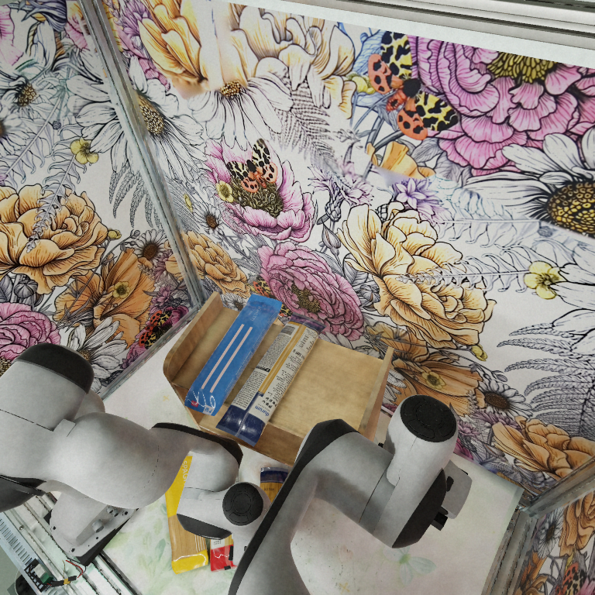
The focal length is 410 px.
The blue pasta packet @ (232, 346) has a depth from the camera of 80.7 cm.
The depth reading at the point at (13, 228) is 89.5 cm.
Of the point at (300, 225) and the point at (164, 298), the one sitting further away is the point at (164, 298).
